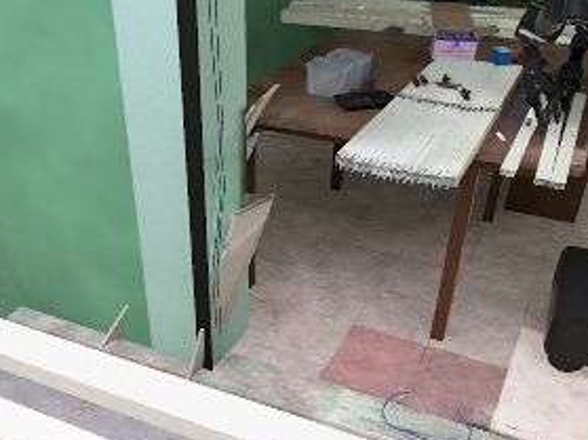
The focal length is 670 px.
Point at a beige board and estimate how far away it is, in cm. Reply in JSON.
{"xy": [232, 257], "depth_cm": 227.9}
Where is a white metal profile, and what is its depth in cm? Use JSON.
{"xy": [563, 161], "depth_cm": 197.4}
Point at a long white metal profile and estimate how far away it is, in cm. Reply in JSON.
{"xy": [466, 156], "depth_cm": 194.9}
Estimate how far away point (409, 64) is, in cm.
285.3
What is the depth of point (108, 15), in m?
1.846
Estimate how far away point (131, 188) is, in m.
2.143
